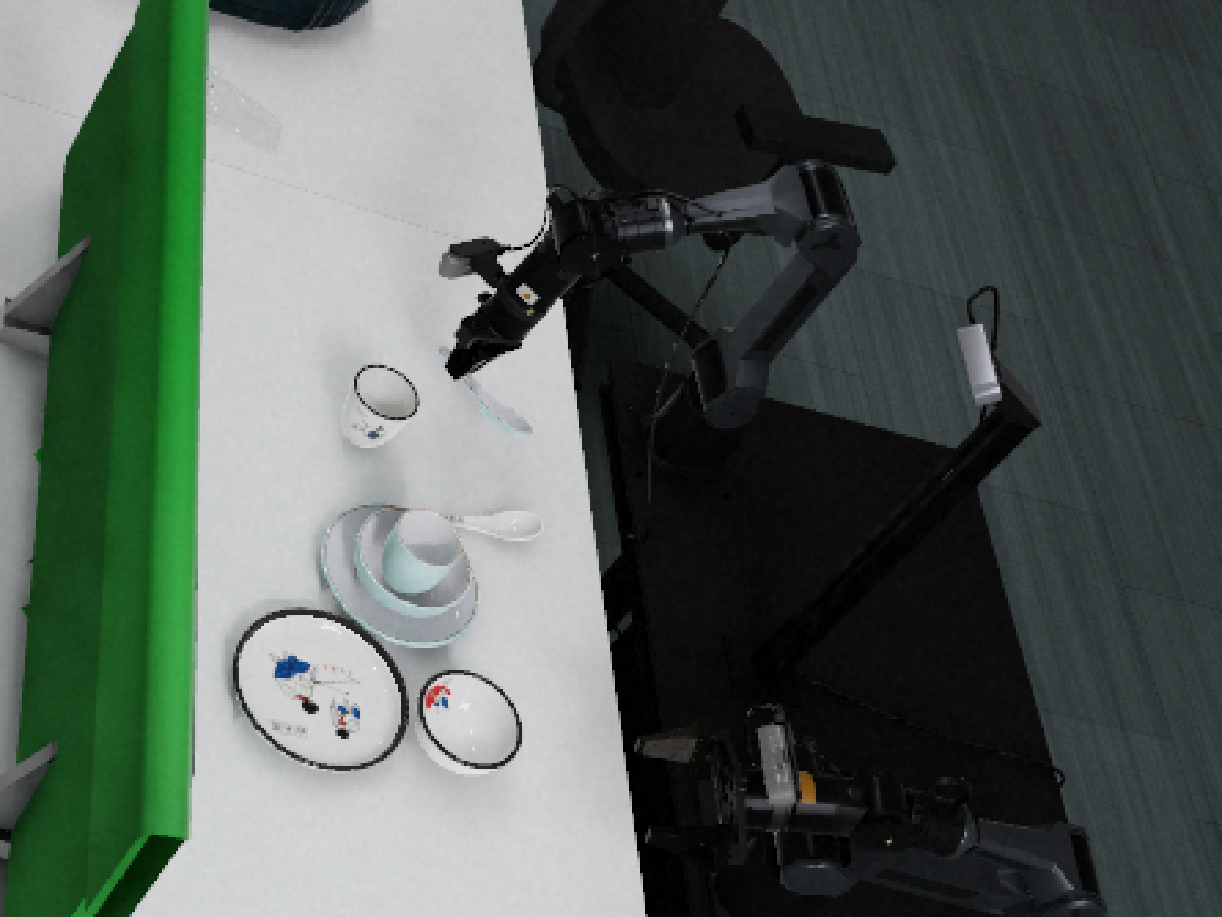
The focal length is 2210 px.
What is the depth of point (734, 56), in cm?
373.0
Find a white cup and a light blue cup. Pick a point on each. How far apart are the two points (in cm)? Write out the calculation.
White cup: pixel (374, 404), depth ≈ 244.4 cm
Light blue cup: pixel (407, 550), depth ≈ 224.7 cm
Gap across the image ≈ 16.1 cm
Depth gap = 244.4 - 224.7 = 19.7 cm
Distance = √(gap across the image² + depth gap²) = √(16.1² + 19.7²) = 25.4 cm
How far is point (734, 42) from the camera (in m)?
3.756
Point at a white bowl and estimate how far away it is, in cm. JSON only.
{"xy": [484, 726], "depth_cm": 224.0}
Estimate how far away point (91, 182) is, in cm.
228.1
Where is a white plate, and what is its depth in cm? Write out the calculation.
Position in the image: (303, 671)
Opposite edges: (253, 623), (387, 757)
Span in the image = √((387 - 253)² + (757 - 623)²) = 190 px
Actual span ≈ 18.7 cm
Distance = focal length · actual span / span in the image = 2210 · 18.7 / 190 = 217.5 cm
